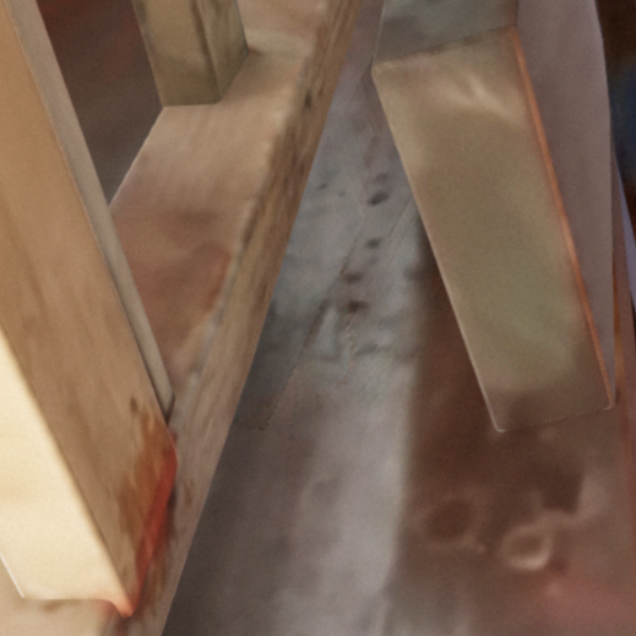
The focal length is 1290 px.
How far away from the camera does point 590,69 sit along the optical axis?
330 mm

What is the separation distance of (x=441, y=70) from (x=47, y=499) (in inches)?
3.94

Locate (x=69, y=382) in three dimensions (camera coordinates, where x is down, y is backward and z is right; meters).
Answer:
(0.010, -0.203, -0.039)

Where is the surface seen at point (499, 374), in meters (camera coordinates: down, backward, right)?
(0.012, -0.275, 0.038)

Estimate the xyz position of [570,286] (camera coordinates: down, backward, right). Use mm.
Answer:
(-6, -259, 50)

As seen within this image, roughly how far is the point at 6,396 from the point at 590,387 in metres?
0.14

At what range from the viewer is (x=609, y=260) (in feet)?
1.02

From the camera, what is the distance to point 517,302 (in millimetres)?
262

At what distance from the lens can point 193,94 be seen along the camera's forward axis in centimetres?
33.2

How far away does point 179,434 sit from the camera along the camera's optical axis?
0.25 metres

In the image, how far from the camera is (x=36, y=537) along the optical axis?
215 millimetres

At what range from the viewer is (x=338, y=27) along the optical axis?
0.37m

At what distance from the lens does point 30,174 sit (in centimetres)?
19.1

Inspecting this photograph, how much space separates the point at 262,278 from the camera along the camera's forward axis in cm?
30.1
